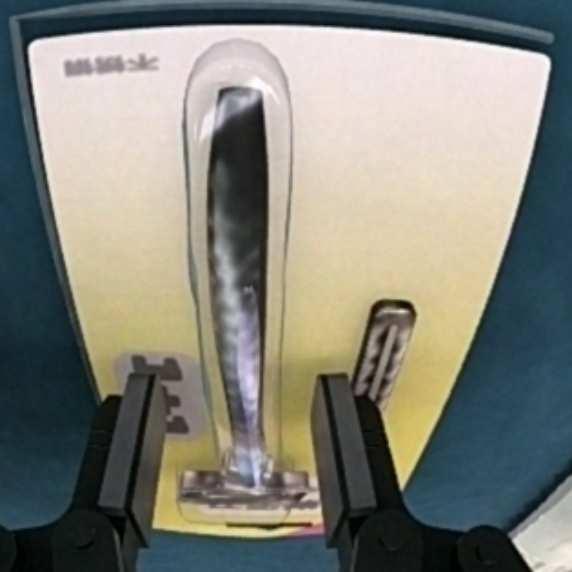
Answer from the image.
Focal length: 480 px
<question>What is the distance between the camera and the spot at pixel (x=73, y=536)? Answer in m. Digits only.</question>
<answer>0.070</answer>
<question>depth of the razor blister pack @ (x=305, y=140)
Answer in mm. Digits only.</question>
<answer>81</answer>
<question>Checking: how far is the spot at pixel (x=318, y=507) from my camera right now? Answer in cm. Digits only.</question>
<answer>16.6</answer>
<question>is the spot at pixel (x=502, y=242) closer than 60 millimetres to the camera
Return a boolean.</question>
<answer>False</answer>
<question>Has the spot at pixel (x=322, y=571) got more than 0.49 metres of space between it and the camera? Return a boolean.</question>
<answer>False</answer>
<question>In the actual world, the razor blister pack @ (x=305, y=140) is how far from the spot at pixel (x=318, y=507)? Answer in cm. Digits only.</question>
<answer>13.9</answer>
